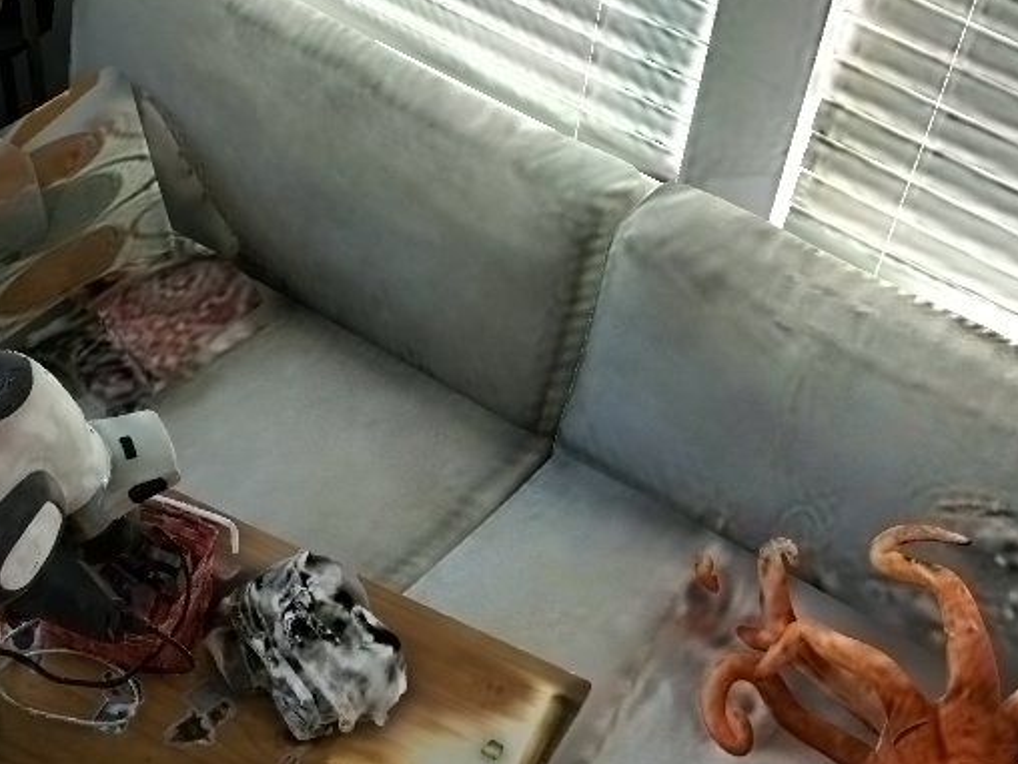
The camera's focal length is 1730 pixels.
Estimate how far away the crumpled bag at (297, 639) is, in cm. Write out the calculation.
Physical size ≈ 15.7 cm
Opposite edges: (255, 577), (354, 721)
Size in the image = √((354 - 255)² + (721 - 577)²) = 175 px
Distance = focal length · physical size / size in the image = 1730 · 15.7 / 175 = 155.2 cm
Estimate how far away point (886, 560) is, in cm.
207.3
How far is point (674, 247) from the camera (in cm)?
223.1
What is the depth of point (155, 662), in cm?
149.6
